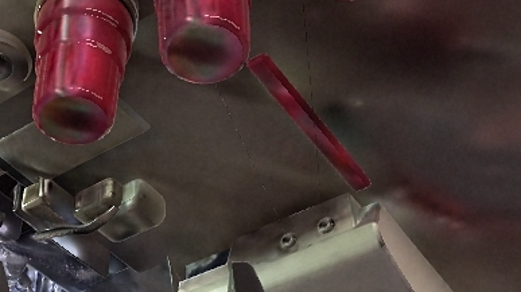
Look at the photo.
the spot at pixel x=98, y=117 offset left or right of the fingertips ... 0.006 meters to the left
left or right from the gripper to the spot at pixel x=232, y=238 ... Right
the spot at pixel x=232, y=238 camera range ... 0.263 meters
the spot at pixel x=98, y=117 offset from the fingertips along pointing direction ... 0.041 meters
